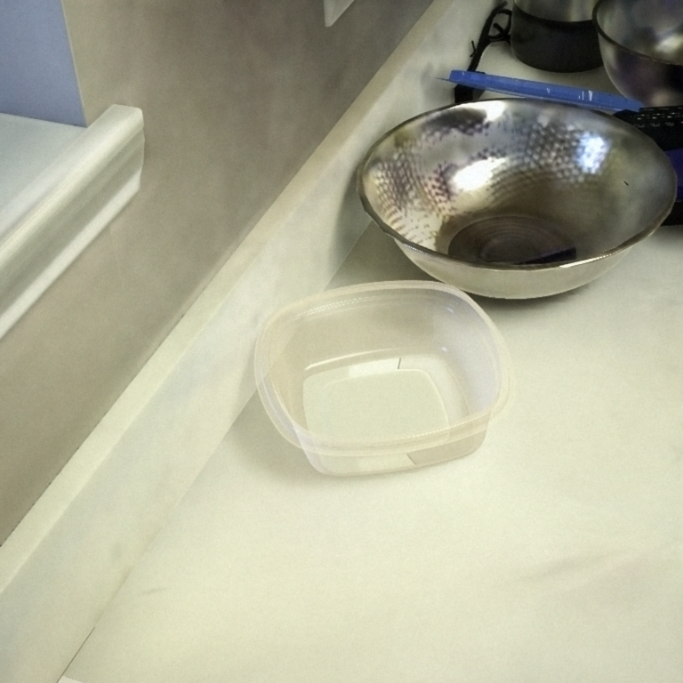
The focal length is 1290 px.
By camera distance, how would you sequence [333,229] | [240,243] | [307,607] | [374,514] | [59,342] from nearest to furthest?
1. [59,342]
2. [307,607]
3. [374,514]
4. [240,243]
5. [333,229]

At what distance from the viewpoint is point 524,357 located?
1.016m

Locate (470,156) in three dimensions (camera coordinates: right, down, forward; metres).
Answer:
(0.118, -0.169, 1.174)

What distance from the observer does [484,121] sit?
1.168 meters

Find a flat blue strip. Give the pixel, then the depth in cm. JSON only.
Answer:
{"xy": [565, 96], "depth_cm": 114.7}

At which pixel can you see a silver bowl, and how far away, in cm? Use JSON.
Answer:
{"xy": [540, 215], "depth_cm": 115.7}

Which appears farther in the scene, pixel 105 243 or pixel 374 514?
pixel 374 514

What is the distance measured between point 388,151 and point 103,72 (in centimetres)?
41.7

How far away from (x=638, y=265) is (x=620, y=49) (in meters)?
0.241

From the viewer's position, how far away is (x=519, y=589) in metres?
0.839

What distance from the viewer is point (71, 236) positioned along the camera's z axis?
0.723m

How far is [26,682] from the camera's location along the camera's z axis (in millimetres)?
765

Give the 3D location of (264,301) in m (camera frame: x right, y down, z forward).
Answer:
(-0.059, -0.030, 0.981)

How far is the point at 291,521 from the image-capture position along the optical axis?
0.895 m

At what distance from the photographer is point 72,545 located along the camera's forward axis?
0.782 m

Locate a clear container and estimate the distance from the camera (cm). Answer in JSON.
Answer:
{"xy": [324, 413], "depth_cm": 97.7}

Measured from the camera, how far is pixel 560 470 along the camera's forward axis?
0.919m

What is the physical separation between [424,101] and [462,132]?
0.313 ft

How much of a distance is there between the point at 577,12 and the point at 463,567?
0.696 metres

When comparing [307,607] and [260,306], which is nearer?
[307,607]
